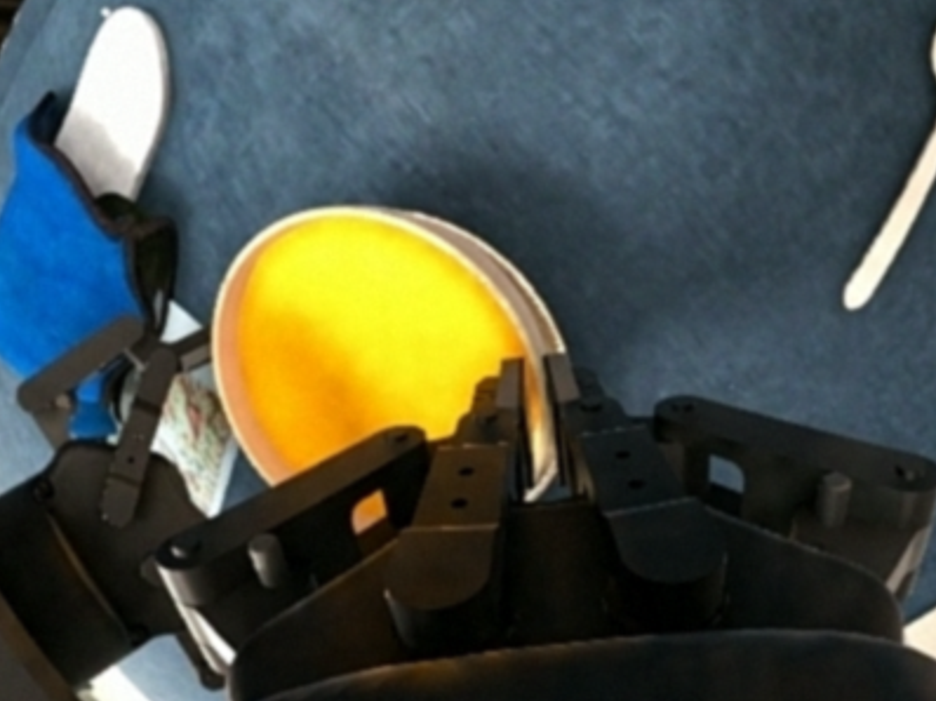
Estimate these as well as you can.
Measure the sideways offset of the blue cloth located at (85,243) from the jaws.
Left: 210 mm.

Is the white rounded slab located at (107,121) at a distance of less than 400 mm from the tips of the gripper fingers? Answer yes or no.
Yes.

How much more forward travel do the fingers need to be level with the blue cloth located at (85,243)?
Approx. 68 mm.

